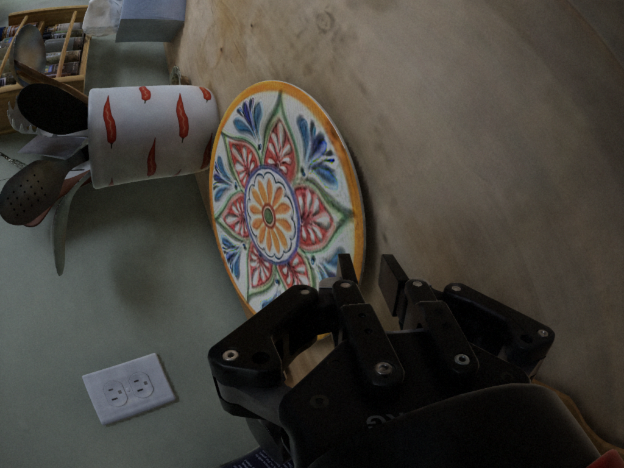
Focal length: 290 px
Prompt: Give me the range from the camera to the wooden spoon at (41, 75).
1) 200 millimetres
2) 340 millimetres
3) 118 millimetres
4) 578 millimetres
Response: 1

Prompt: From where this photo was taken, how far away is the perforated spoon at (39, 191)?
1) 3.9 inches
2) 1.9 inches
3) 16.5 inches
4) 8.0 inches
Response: 4

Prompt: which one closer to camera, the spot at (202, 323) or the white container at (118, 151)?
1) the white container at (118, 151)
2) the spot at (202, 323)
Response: 1

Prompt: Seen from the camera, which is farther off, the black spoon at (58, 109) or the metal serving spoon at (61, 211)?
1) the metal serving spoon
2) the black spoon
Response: 1

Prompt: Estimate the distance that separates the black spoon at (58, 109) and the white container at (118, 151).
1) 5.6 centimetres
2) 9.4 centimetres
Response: 2

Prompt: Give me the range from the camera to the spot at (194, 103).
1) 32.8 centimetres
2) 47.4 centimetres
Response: 1

